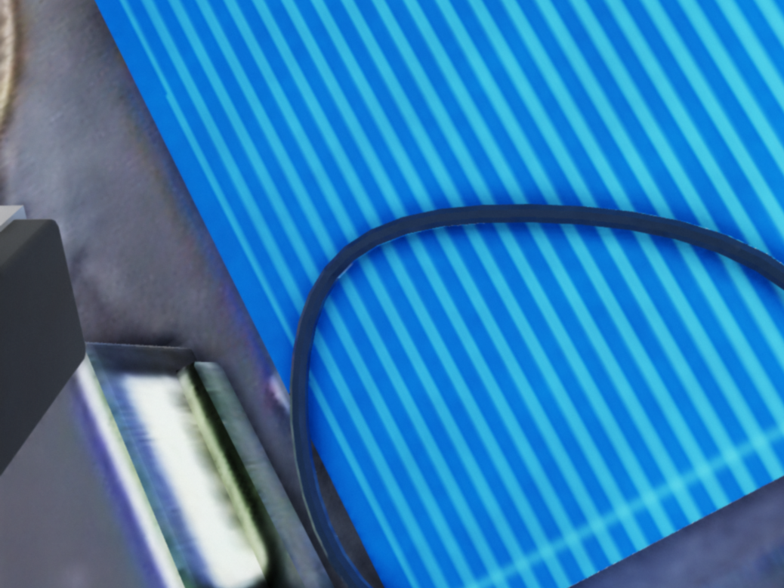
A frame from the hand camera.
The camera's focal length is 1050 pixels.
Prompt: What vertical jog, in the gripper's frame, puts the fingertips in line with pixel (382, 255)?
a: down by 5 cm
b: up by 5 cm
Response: a

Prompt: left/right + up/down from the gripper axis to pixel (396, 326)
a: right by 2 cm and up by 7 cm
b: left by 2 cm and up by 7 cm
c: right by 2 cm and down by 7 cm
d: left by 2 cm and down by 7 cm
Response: d

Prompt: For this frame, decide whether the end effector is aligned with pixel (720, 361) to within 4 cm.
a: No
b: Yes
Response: a

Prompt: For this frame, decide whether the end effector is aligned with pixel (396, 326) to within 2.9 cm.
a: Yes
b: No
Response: b

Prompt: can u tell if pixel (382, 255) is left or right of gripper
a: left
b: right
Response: a

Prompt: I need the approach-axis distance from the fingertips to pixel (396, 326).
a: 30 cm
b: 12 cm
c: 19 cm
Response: b

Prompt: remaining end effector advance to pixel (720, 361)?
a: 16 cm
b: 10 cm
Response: b

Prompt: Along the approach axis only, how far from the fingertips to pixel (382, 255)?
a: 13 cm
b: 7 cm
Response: a

